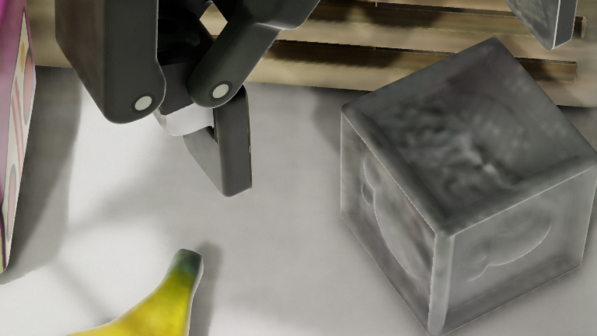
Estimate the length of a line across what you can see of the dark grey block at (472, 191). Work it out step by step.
Real size ≈ 7.5 cm
Edge pixels: (413, 72), (524, 294)
Apparent size = √((524 − 413)² + (294 − 72)²) = 248 px
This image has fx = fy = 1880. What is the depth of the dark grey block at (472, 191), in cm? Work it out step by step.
Distance = focal length × real size / apparent size = 1880 × 7.5 / 248 = 56.9 cm
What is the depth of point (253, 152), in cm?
59.6
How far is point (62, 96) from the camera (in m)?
0.61
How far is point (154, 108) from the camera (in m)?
0.40
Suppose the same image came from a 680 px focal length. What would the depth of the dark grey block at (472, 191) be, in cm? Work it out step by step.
Distance = focal length × real size / apparent size = 680 × 7.5 / 248 = 20.6 cm
